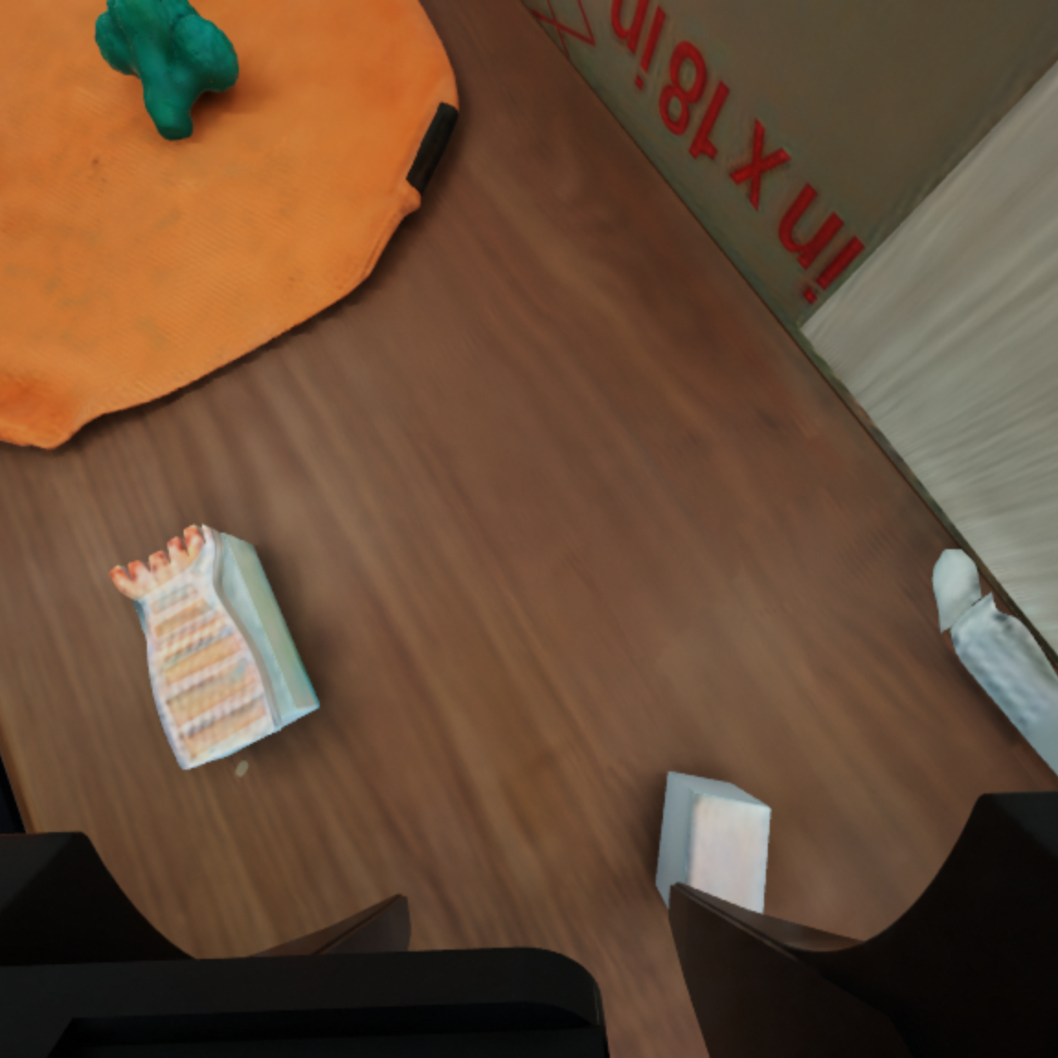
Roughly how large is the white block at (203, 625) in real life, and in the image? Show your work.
Physical size ≈ 7.2 cm
Opposite edges: (168, 541), (252, 741)
Size in the image = sqrt((252 - 168)^2 + (741 - 541)^2) = 217 px
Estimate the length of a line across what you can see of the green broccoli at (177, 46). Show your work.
Physical size ≈ 3.9 cm
Opposite edges: (137, 76), (212, 22)
Size in the image = sqrt((212 - 137)^2 + (76 - 22)^2) = 92 px
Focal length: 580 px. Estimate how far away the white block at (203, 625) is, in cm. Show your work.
Distance from the camera = focal length * physical size / size in the image = 580 * 7.2 / 217 = 19.2 cm
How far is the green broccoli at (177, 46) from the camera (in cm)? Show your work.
Distance from the camera = focal length * physical size / size in the image = 580 * 3.9 / 92 = 24.6 cm
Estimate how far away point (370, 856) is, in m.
0.194
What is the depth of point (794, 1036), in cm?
7.7
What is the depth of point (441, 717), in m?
0.203
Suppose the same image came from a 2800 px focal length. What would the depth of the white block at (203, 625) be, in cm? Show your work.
Distance from the camera = focal length * physical size / size in the image = 2800 * 7.2 / 217 = 92.9 cm
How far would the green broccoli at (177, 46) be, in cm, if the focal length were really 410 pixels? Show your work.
Distance from the camera = focal length * physical size / size in the image = 410 * 3.9 / 92 = 17.4 cm
